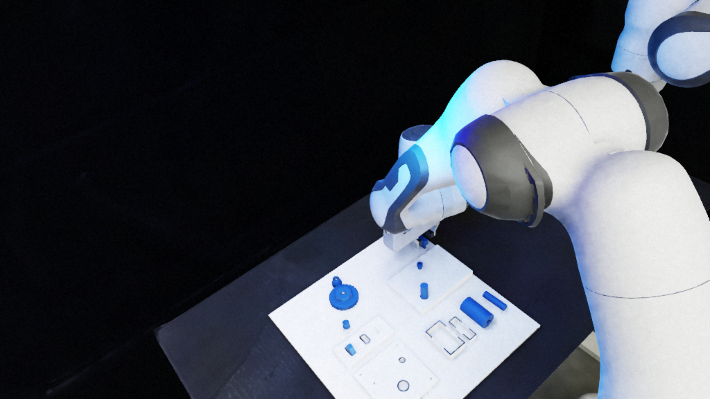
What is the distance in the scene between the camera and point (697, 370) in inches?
15.63

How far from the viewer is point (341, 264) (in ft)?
3.636

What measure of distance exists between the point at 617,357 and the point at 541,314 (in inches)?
22.17

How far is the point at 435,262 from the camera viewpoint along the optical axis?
1067 millimetres

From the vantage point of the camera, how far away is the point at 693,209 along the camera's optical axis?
38.9cm

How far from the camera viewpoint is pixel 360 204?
1252 millimetres

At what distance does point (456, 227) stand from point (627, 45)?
52.6 cm

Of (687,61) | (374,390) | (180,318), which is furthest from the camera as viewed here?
(180,318)

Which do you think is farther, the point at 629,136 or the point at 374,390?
the point at 374,390

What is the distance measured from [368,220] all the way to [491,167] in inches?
30.34

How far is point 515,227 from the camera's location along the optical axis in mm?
1142

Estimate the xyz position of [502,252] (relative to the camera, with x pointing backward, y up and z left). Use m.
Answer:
(-1.093, -0.117, -0.326)

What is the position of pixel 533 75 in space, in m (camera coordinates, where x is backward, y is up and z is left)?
(-0.555, 0.140, -0.200)

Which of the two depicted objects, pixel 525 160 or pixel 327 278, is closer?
pixel 525 160

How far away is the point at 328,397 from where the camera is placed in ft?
2.936

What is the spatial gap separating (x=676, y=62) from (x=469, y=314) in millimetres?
545

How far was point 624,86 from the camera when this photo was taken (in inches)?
18.72

